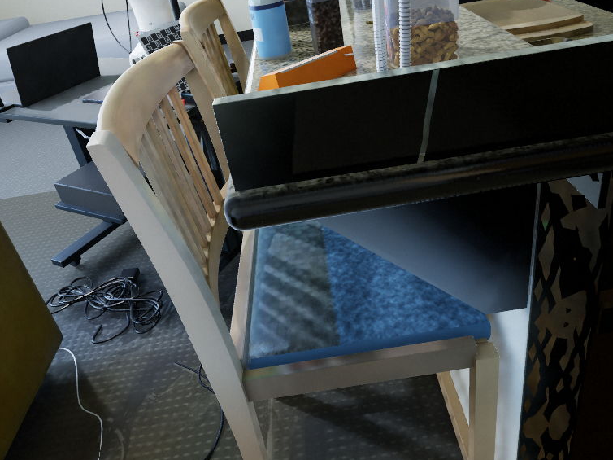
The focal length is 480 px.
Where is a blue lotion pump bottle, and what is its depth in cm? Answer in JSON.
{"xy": [267, 41], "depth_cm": 92.5}
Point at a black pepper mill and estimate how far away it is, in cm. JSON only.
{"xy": [326, 1], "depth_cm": 88.7}
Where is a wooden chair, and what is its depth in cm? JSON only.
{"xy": [284, 327], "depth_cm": 79.3}
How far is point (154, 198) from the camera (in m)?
0.589
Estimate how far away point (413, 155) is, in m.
0.516
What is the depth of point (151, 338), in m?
1.666
